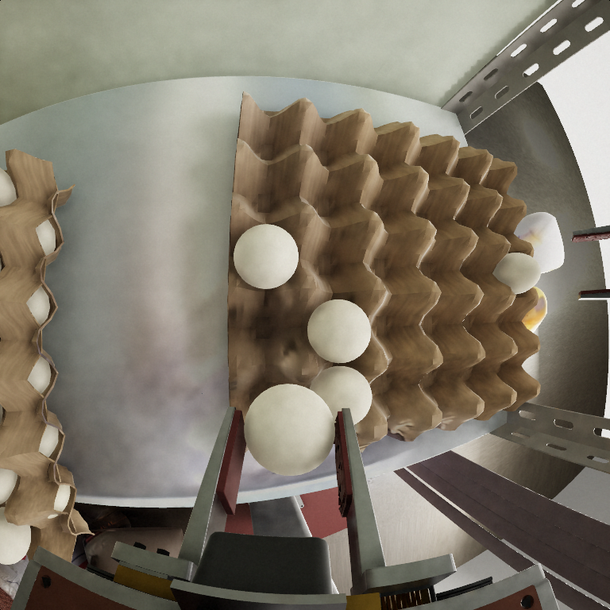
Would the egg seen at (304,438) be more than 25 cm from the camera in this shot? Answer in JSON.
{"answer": false}
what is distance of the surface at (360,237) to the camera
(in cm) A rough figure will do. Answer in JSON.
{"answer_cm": 21}
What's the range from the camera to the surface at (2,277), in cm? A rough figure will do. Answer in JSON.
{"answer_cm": 12}
